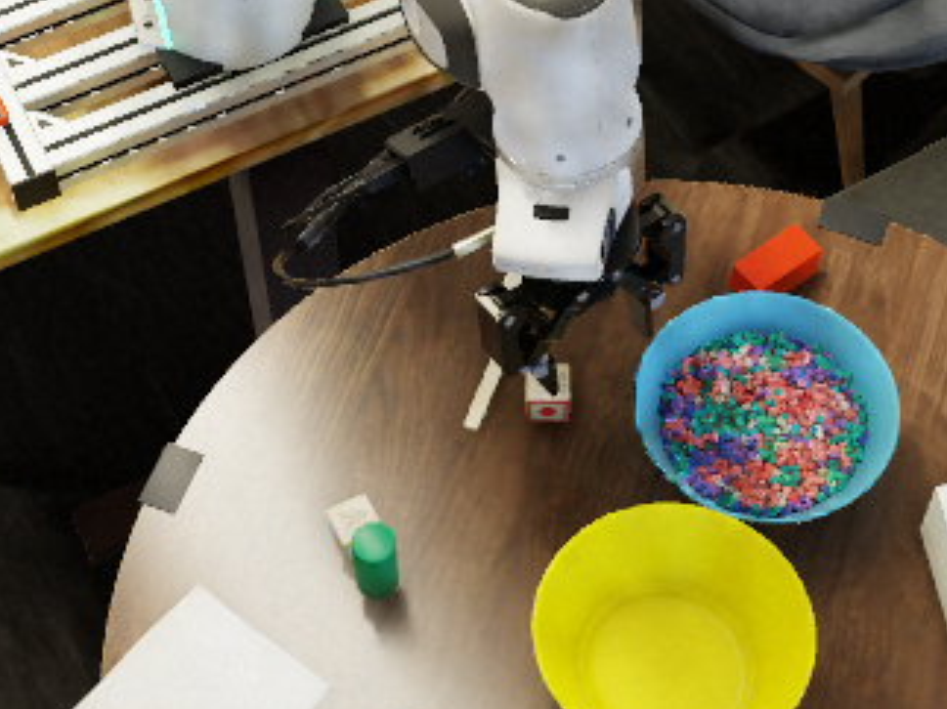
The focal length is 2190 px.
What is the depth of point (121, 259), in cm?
276.4
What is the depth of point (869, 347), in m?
1.483
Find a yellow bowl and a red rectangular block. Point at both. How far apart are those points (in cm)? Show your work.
Yellow bowl: at (667, 596), depth: about 145.3 cm
Red rectangular block: at (798, 250), depth: about 157.1 cm
Offset across the image: about 25.5 cm
Depth offset = 157.1 - 145.3 = 11.8 cm
Total distance = sqrt(offset across the image^2 + depth offset^2) = sqrt(25.5^2 + 11.8^2) = 28.1 cm
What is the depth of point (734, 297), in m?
1.507
